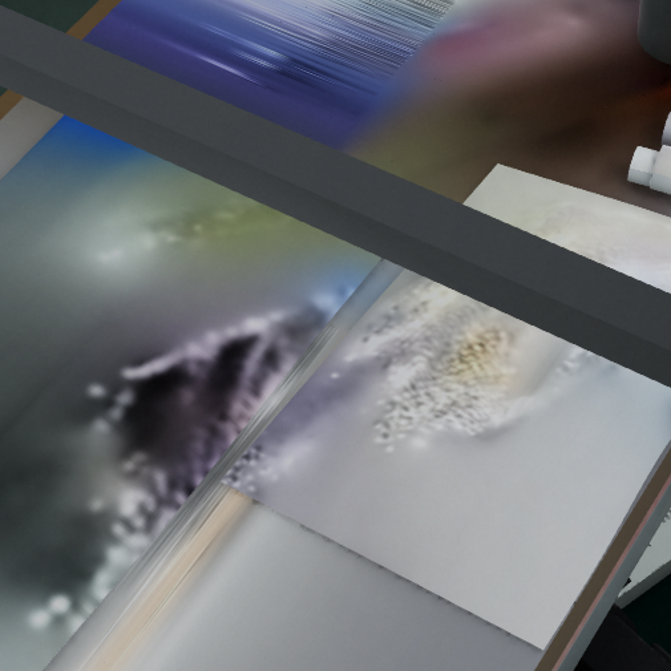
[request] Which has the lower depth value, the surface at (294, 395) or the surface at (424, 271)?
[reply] surface at (424, 271)
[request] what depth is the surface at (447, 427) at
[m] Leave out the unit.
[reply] 1.16
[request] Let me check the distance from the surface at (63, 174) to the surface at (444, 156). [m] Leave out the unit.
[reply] 0.29
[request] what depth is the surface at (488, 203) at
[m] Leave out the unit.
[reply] 1.31
